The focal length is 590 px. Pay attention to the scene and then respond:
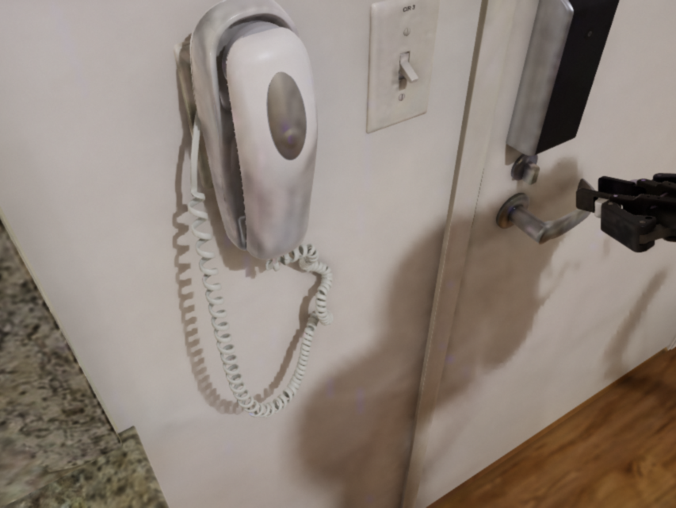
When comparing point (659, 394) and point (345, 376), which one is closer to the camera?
point (345, 376)

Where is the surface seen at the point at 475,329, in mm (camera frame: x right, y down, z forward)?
(215, 117, 928)

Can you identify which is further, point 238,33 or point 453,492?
point 453,492

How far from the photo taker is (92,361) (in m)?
0.525

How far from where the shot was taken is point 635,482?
144.1cm

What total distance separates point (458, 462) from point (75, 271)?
1.060 metres

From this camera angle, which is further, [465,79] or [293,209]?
[465,79]

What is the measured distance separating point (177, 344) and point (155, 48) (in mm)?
290

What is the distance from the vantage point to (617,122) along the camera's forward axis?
776 millimetres

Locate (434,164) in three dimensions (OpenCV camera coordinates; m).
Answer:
(0.100, -0.092, 0.618)

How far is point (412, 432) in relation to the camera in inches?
40.86

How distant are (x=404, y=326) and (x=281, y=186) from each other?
437 millimetres

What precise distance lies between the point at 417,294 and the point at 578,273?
1.312 ft

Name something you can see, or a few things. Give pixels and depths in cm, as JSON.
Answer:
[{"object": "light switch", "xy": [399, 102], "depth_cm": 52.9}, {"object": "white coiled telephone cable", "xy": [323, 316], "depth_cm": 60.3}, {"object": "white telephone handset", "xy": [257, 67], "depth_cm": 34.3}]

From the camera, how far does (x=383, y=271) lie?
0.686 m

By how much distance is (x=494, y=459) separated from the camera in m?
1.445

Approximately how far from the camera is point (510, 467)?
1.470 m

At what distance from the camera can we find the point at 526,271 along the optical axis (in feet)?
2.950
